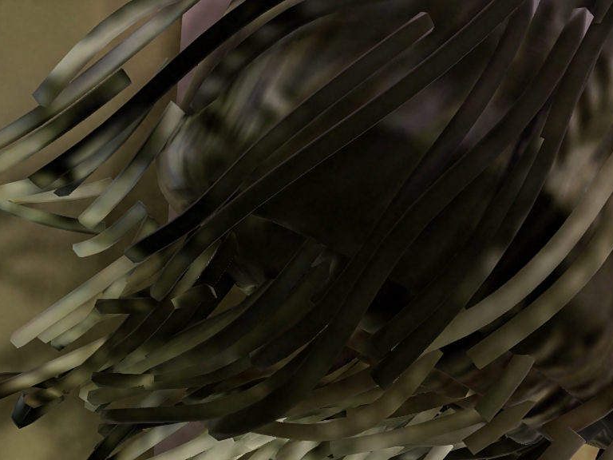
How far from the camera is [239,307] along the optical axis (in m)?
0.10

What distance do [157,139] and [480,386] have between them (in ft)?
0.23

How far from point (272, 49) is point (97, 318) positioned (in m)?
0.06

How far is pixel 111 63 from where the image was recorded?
0.11 metres

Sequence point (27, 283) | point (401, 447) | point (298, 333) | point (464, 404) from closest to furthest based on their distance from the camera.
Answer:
point (298, 333) → point (464, 404) → point (401, 447) → point (27, 283)

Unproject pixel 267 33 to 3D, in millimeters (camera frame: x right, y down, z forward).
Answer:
(-6, -30, 94)

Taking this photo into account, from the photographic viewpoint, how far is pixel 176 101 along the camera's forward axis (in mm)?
181

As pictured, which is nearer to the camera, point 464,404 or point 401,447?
point 464,404

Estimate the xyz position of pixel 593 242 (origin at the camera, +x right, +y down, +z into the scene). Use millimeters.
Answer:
(42, 2, 89)

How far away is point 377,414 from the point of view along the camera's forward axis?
0.10m

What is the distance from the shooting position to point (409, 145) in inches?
3.54

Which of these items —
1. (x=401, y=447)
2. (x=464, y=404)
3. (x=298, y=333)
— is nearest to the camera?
(x=298, y=333)

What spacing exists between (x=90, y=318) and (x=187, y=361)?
0.02 meters

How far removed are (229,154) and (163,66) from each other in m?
0.03

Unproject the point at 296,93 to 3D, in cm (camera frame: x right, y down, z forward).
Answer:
(-0.2, -2.1, 9.4)

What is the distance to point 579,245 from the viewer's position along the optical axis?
0.10 m

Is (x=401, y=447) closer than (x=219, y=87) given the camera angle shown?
No

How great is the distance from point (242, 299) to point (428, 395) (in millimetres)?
89

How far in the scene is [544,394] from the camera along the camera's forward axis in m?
0.11

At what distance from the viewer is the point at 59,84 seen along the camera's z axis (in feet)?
0.33

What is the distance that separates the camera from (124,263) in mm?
112

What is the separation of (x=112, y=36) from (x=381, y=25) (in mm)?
45
